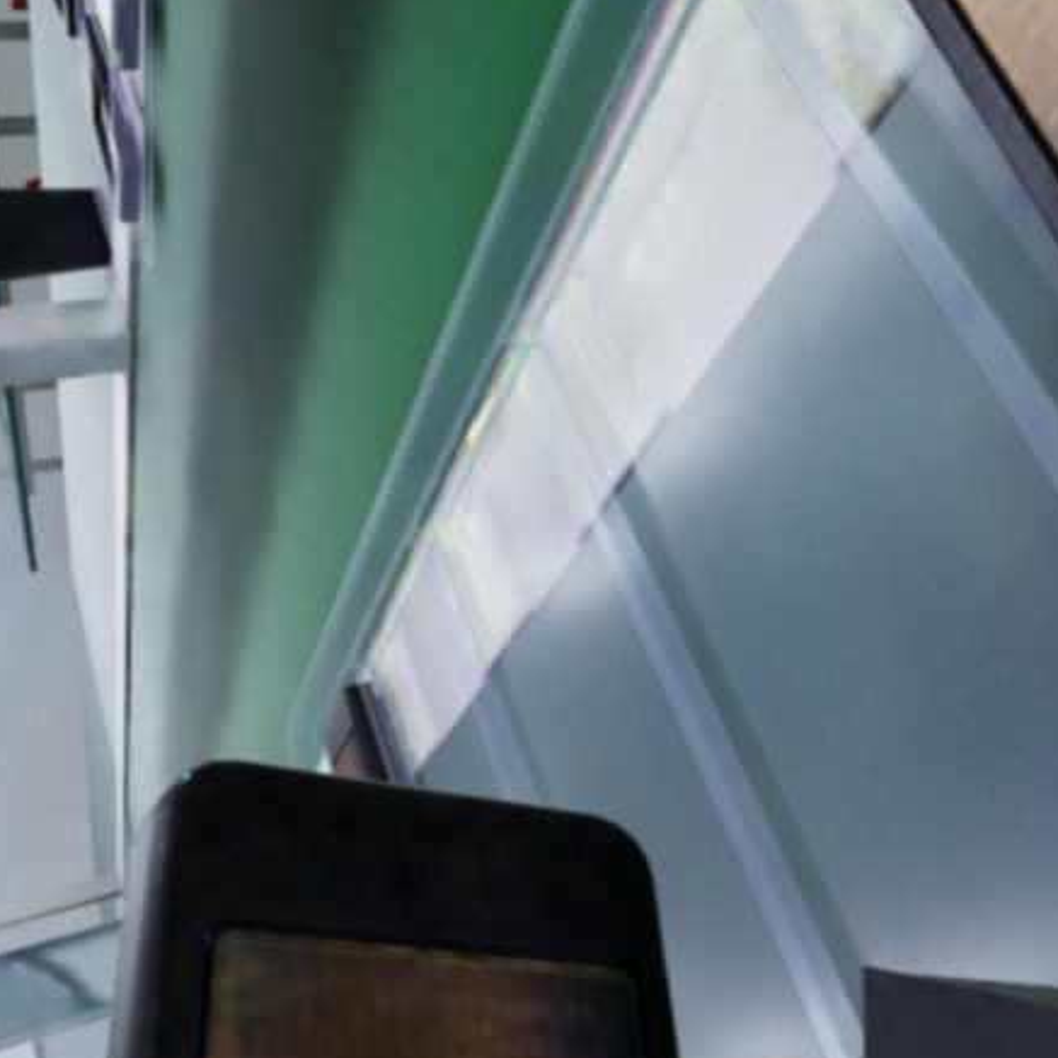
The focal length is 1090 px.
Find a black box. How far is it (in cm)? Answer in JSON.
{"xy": [27, 223], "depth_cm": 81.8}
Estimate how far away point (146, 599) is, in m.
1.117
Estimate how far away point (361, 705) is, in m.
0.396
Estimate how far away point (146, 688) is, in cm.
127.1
